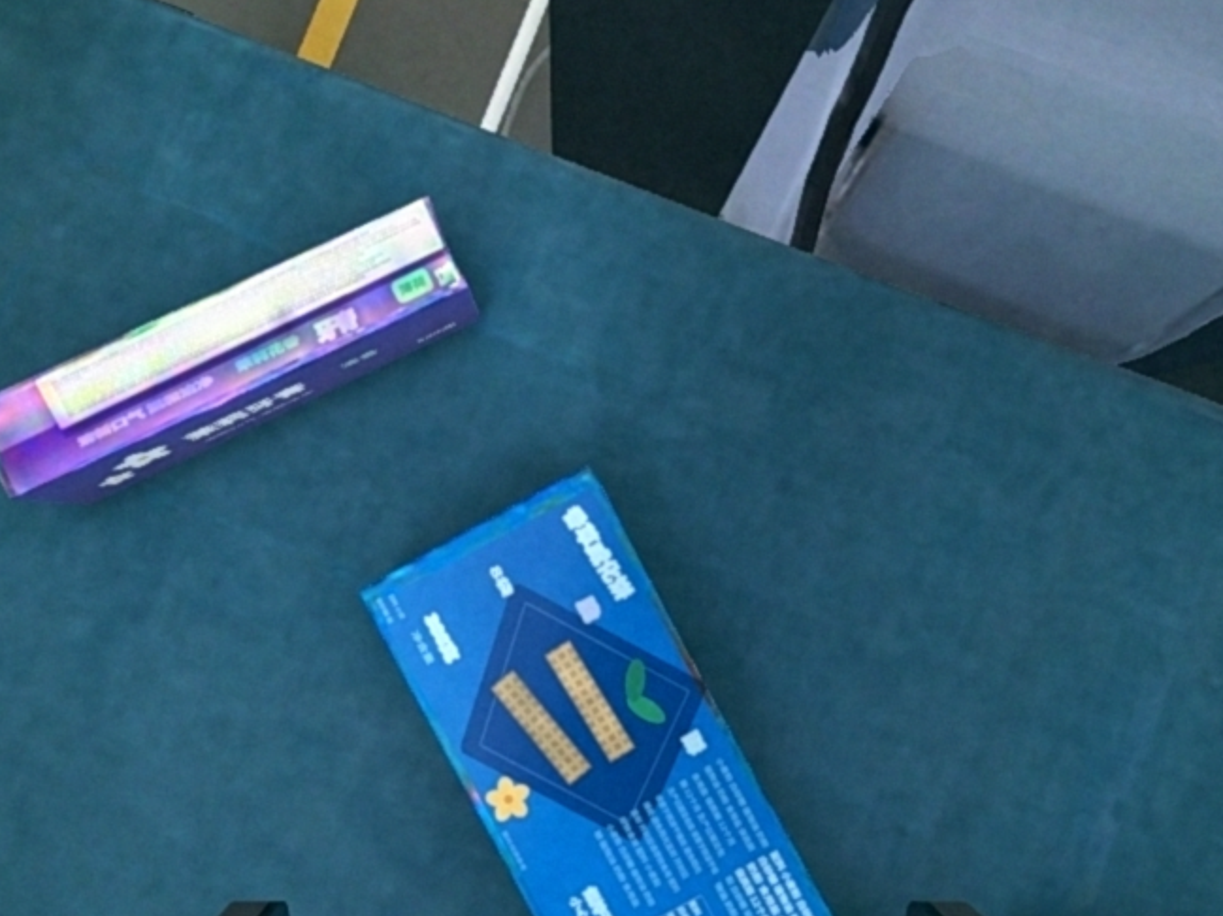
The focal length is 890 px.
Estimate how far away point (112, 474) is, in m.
0.356
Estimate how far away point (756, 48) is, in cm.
46.6
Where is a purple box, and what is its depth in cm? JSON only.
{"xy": [306, 321], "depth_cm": 33.0}
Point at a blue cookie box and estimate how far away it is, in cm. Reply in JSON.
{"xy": [538, 698], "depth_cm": 33.0}
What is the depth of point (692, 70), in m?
0.509
